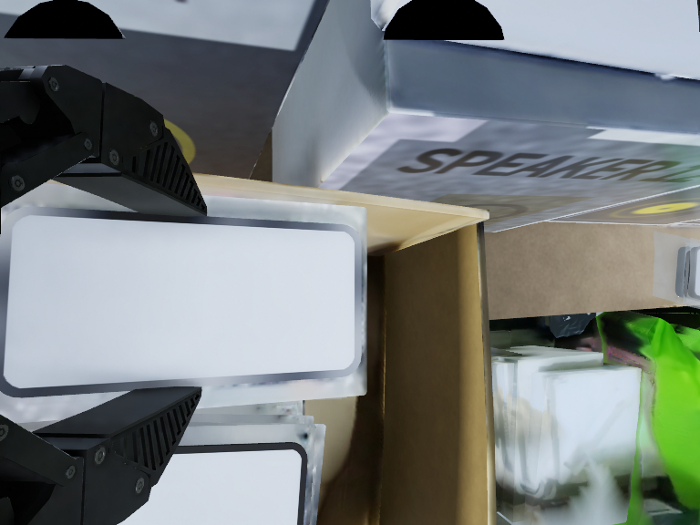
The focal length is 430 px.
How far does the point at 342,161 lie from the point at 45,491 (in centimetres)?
17.8

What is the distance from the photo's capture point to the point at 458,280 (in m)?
0.32

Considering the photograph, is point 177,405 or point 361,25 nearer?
point 177,405

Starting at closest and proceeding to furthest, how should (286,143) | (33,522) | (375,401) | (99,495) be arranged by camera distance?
(33,522), (99,495), (286,143), (375,401)

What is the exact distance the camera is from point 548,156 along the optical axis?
230mm

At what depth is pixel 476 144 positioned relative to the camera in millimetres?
205

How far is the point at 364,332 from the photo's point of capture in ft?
0.73

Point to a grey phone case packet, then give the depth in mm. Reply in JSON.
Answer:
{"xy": [664, 282], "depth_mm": 647}

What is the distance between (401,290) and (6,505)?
1.140 feet

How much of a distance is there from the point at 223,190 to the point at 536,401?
2.998 feet

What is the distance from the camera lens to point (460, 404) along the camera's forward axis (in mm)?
307

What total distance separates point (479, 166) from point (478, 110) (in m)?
0.07

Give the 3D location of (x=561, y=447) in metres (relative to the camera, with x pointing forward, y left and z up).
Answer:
(0.917, -0.457, -0.400)

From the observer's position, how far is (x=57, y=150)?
0.10 meters

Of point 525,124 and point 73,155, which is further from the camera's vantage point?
point 525,124

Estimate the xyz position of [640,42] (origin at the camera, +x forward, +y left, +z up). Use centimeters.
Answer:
(17.2, -11.8, 8.9)

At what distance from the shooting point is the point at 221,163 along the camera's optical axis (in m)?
0.42

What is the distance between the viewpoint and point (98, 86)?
120 mm
